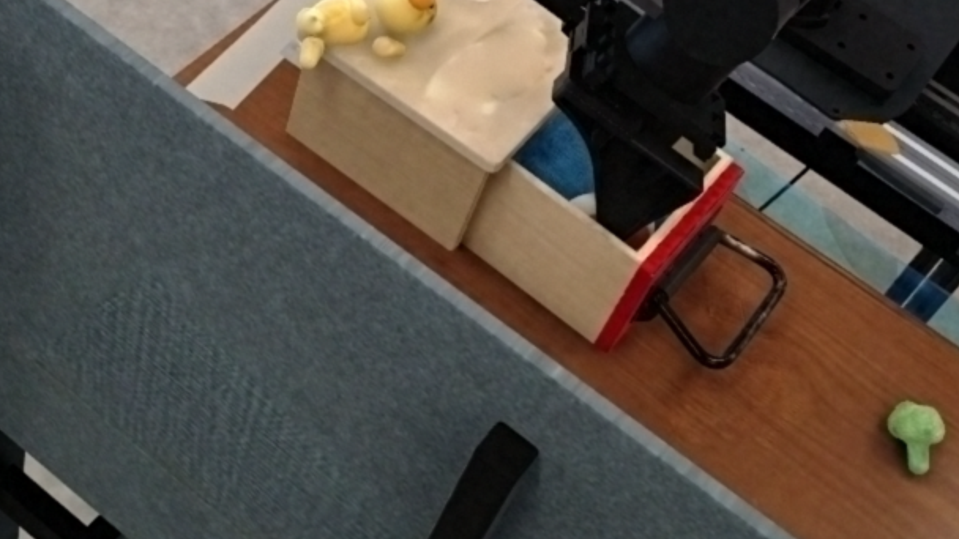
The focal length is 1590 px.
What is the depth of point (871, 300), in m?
1.038
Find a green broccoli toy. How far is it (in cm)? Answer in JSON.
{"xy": [909, 426], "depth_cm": 94.8}
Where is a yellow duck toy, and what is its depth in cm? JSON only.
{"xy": [349, 13], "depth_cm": 92.2}
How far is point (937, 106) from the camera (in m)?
1.150
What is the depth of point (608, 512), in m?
0.632
